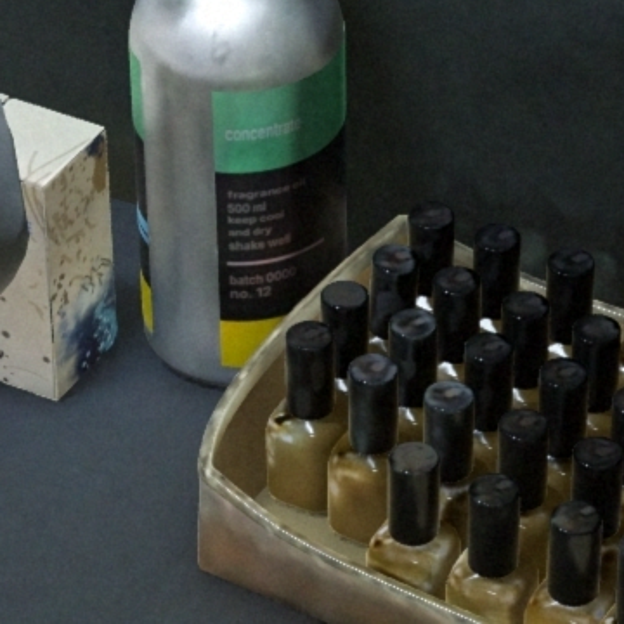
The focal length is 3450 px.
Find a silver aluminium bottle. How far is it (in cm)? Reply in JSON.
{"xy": [231, 42], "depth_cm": 109.5}
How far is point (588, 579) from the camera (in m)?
1.027
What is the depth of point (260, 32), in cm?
109.7
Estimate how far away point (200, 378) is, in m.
1.169
